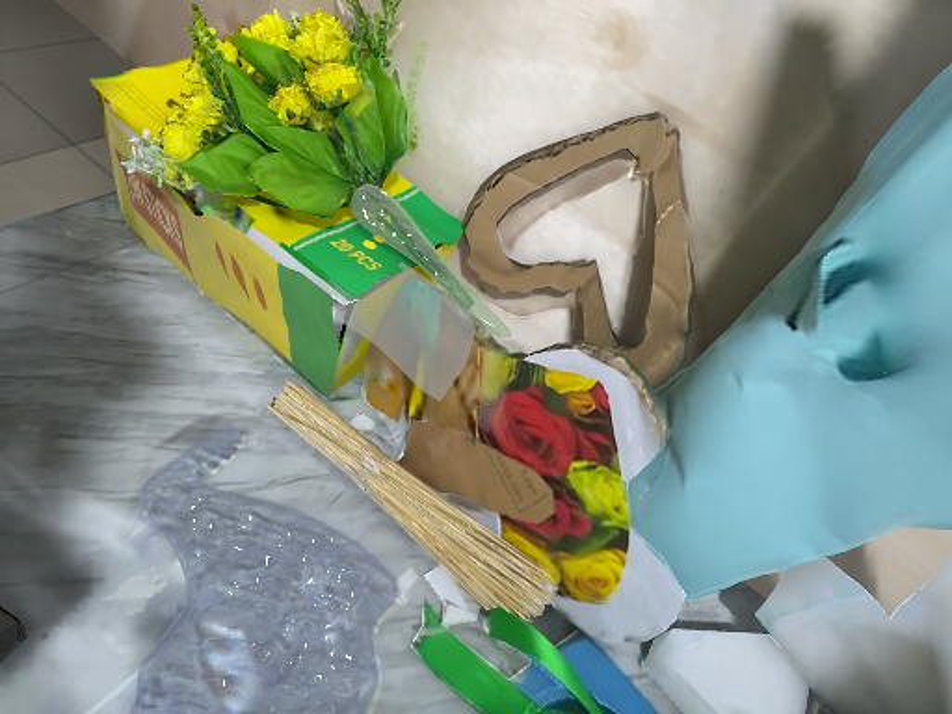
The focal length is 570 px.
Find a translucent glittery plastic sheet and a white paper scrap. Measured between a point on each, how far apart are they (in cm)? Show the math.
Translucent glittery plastic sheet: pixel (246, 631), depth ≈ 27.4 cm
White paper scrap: pixel (443, 582), depth ≈ 34.1 cm
Gap in the image plane ≈ 9.1 cm
Depth gap = 34.1 − 27.4 = 6.7 cm
Distance = √(gap in the image plane² + depth gap²) = √(9.1² + 6.7²) = 11.3 cm
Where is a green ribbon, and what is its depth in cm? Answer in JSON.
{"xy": [454, 670], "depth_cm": 31.3}
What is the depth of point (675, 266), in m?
0.31
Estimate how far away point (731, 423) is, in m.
0.26
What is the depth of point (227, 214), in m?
0.34
